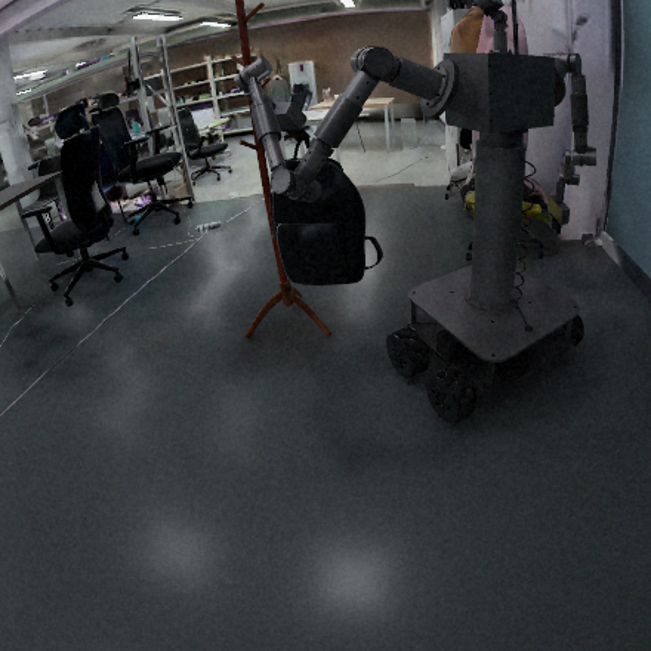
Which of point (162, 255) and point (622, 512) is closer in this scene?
point (622, 512)

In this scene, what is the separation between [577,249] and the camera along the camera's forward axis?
209.9 centimetres

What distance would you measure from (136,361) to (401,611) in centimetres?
152.3

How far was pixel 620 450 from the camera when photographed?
3.456 feet

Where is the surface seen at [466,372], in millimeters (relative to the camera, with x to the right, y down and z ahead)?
(464, 162, 1284)

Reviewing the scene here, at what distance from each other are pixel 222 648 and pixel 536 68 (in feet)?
5.729

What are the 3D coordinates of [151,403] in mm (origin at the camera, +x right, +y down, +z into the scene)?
(-715, 333, 1558)

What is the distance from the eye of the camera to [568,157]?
1192 millimetres

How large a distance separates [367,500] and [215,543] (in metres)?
0.468

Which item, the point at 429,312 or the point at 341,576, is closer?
the point at 341,576

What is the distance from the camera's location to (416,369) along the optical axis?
1.410 metres

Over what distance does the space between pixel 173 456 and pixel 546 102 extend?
5.454 feet

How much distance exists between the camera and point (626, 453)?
103.7cm

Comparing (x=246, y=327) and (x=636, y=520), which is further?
(x=246, y=327)

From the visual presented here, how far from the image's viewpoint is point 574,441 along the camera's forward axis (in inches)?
44.70

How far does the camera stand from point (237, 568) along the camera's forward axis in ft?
3.246

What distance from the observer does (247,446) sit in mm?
1350
